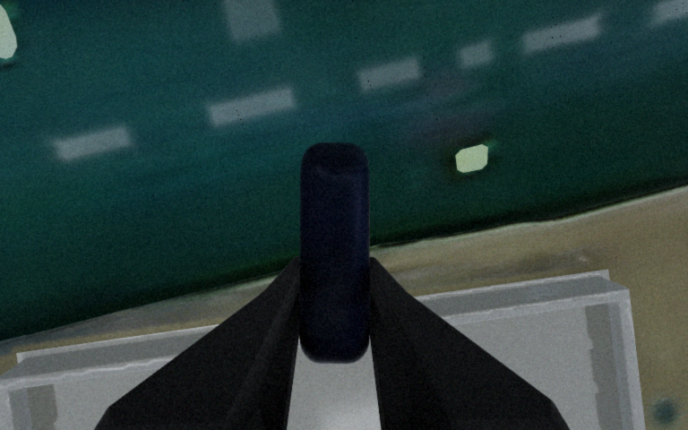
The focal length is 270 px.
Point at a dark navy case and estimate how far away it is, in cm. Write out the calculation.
Position in the image: (331, 201)
Opposite edges: (334, 142), (334, 364)
Size in pixels = 364 - 142 = 222 px
True size ≈ 8.3 cm
Distance from the camera = focal length × true size / size in pixels = 270 × 8.3 / 222 = 10.1 cm
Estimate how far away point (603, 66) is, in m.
0.206
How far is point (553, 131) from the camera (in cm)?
20.5
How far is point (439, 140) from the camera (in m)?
0.203
